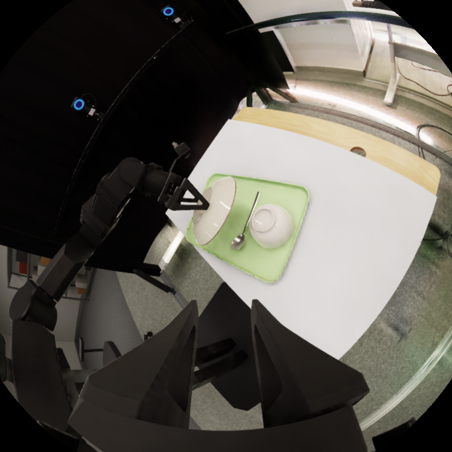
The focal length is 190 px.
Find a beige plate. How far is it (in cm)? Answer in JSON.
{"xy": [219, 196], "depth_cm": 38.8}
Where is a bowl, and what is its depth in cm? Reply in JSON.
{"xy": [276, 226], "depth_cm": 41.9}
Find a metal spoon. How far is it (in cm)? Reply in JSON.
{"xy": [238, 241], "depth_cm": 53.2}
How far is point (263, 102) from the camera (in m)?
1.48
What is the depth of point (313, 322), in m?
0.36
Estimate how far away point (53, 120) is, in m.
0.71
